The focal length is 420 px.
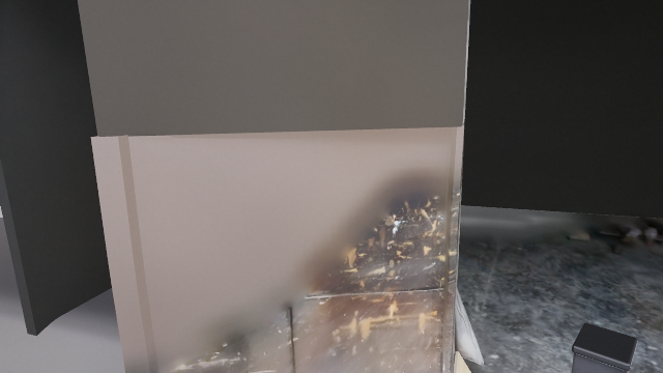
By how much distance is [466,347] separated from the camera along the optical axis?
7.543 ft

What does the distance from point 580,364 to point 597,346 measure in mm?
54

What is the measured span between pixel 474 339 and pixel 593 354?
60.66 inches

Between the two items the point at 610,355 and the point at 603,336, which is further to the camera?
the point at 603,336

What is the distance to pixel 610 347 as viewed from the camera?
941 mm

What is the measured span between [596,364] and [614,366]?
0.119 ft

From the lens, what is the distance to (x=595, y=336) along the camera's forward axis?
985mm

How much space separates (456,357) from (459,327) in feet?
0.644

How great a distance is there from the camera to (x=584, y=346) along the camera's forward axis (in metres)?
0.947

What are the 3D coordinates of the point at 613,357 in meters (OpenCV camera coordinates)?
(0.606, 0.368, 0.906)

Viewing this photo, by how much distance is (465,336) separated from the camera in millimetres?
2311

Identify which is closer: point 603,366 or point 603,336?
point 603,366

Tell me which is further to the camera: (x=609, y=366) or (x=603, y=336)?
(x=603, y=336)

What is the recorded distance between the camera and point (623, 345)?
0.948 meters

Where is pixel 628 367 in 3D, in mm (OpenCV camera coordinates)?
(624, 380, 888)

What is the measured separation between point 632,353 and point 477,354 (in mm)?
1547

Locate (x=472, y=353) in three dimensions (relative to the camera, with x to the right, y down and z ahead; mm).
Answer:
(777, 920, 2320)

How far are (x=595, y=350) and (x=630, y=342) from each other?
3.95 inches

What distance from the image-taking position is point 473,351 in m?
2.333

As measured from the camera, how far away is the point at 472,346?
2338mm

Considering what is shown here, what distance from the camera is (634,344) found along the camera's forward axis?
3.122 ft
